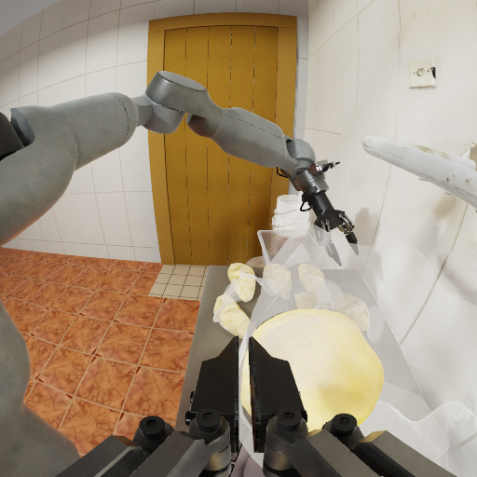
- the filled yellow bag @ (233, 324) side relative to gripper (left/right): left
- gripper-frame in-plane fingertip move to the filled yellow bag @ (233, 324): left by 0.014 m / down by 0.187 m
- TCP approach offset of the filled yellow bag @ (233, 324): 0.406 m
